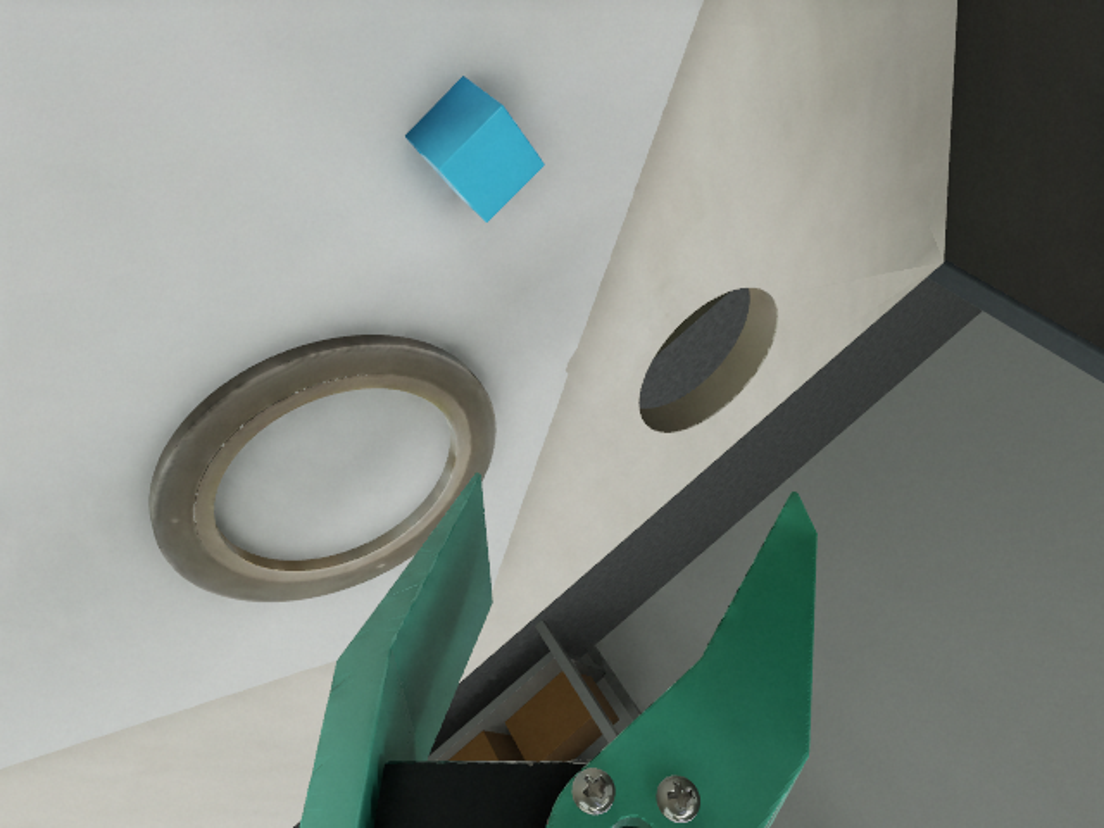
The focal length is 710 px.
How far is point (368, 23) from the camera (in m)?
0.149
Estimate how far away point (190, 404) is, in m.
0.183
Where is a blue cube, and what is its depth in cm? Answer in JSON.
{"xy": [466, 123], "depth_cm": 15.8}
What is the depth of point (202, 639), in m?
0.242
